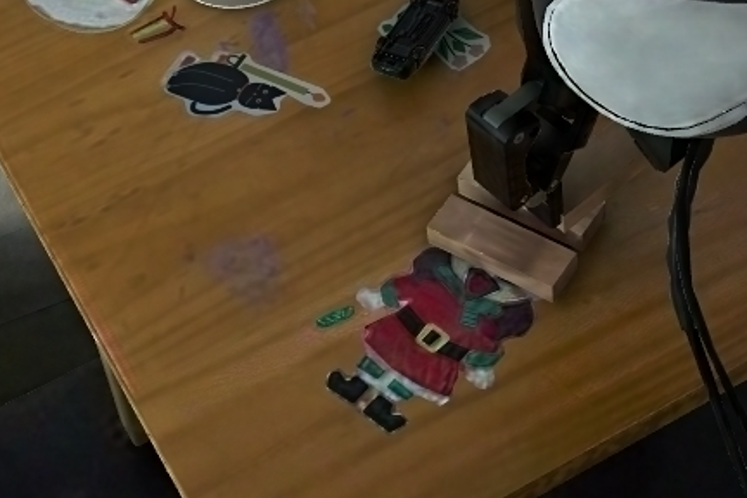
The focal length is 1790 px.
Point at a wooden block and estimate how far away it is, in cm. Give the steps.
Location: (491, 241)
Edges: (436, 215), (568, 279)
Span in the image = √((568 - 436)² + (279 - 215)²) = 147 px
True span ≈ 7.7 cm
Depth = focal length · true span / span in the image = 1790 · 7.7 / 147 = 93.8 cm
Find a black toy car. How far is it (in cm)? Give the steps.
Location: (419, 31)
Edges: (398, 19), (435, 46)
Span in the image = √((435 - 398)² + (46 - 19)²) = 46 px
True span ≈ 2.7 cm
Depth = focal length · true span / span in the image = 1790 · 2.7 / 46 = 105.1 cm
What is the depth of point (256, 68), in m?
1.031
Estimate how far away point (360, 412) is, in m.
0.886
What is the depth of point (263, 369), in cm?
90.8
